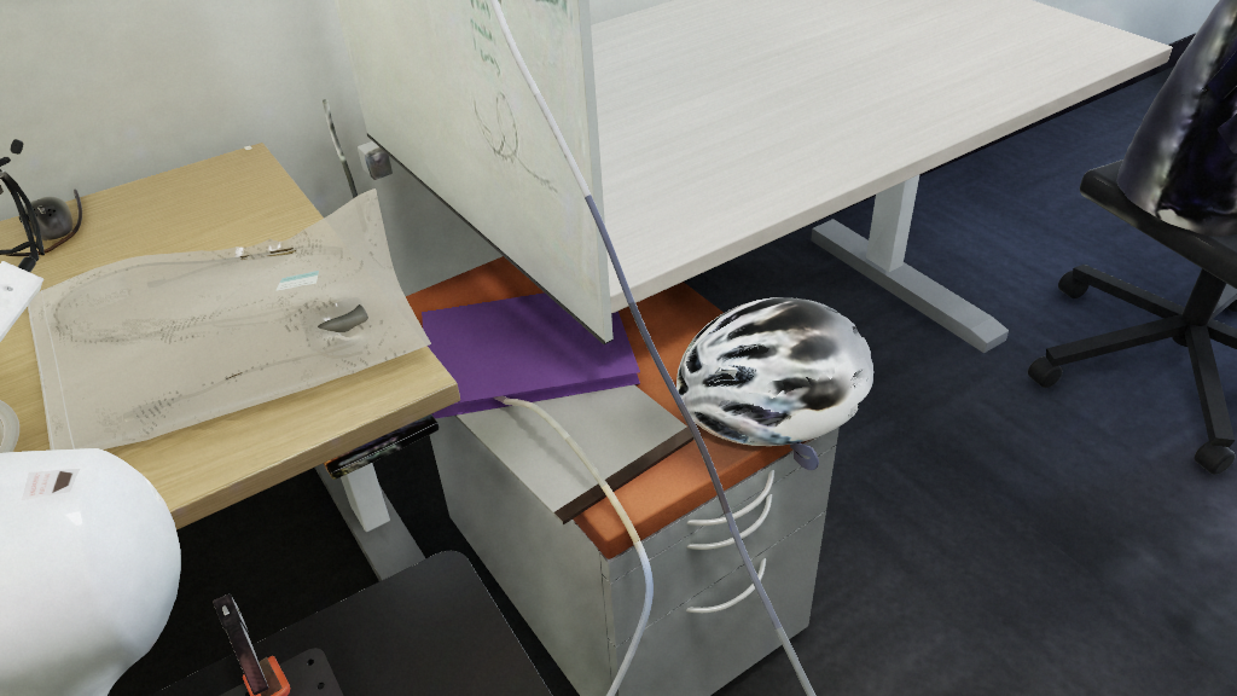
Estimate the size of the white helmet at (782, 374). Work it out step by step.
Physical size ≈ 22.5 cm
Edge pixels: (690, 341), (858, 402)
Size in pixels = √((858 − 690)² + (402 − 341)²) = 179 px
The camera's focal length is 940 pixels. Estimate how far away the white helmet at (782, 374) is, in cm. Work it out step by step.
Distance = focal length × physical size / size in pixels = 940 × 22.5 / 179 = 118.2 cm
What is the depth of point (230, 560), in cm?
178.2
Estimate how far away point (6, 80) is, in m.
1.361
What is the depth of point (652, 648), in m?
1.288
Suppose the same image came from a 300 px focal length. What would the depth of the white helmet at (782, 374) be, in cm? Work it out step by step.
Distance = focal length × physical size / size in pixels = 300 × 22.5 / 179 = 37.7 cm
